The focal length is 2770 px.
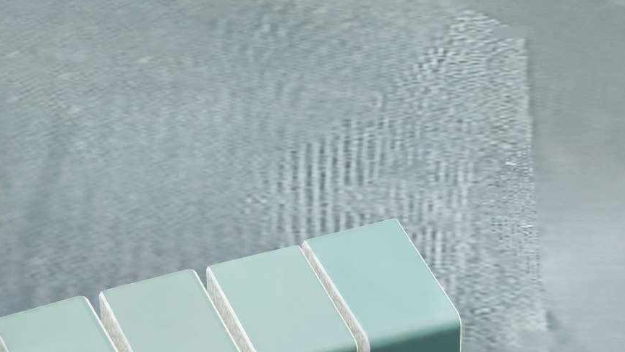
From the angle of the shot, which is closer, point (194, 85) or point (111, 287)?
point (111, 287)

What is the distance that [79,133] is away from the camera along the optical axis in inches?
26.61

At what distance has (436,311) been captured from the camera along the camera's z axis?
560 mm

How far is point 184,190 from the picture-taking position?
65.7cm

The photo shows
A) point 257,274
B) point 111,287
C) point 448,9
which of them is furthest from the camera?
point 448,9

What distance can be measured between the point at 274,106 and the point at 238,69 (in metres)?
0.019

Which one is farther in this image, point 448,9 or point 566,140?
point 448,9

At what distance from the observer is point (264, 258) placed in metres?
0.577

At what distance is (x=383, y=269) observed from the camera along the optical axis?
571mm

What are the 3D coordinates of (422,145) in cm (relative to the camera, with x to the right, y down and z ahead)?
(2.7, -0.7, 67.0)

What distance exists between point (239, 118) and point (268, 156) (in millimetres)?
17

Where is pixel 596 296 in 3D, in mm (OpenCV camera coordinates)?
(64, 27, 623)

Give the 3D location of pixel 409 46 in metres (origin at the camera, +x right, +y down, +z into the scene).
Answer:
(0.025, -0.033, 0.704)

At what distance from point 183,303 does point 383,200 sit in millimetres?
100

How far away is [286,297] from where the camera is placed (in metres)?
0.566

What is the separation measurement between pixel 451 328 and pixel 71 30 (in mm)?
191

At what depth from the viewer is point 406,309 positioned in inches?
22.07

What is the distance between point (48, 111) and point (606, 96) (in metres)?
0.138

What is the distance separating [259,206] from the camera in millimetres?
651

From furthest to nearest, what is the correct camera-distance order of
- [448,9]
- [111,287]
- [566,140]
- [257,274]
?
[448,9] → [566,140] → [111,287] → [257,274]

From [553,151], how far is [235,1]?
0.103m

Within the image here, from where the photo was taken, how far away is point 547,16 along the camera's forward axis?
0.714 m
